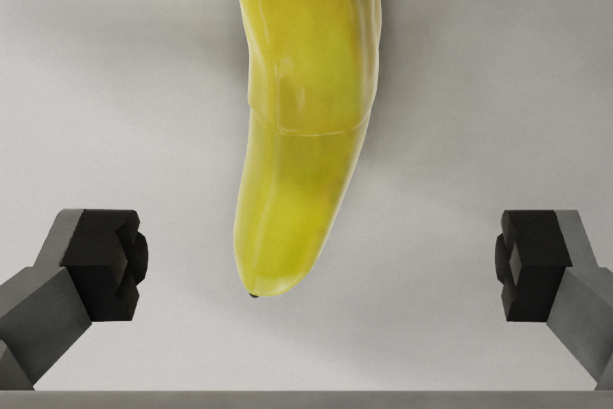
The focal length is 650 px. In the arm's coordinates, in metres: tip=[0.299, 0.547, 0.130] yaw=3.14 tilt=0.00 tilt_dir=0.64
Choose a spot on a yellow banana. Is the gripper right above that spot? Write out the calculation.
Yellow banana: pixel (300, 199)
Going straight down, the gripper lands at: (326, 107)
Offset right in the image: about -0.009 m
Offset up in the image: about -0.034 m
Image right, in the arm's axes = (cos(yaw), sin(yaw)) = (cos(3.14), sin(3.14)) = (-1.000, 0.002)
Image up, in the arm's axes = (-sin(yaw), cos(yaw)) = (-0.002, -1.000)
Move = offset right * image right + offset up * image up = -0.009 * (-1.000, 0.002) + (-0.034) * (-0.002, -1.000) = (0.009, 0.034) m
Goal = tip + move = (0.299, 0.547) + (0.009, 0.034) = (0.308, 0.581) m
Length of the move = sqrt(0.009^2 + 0.034^2) = 0.035 m
Lined up (within 0.02 m)? 0.035 >= 0.02, so no
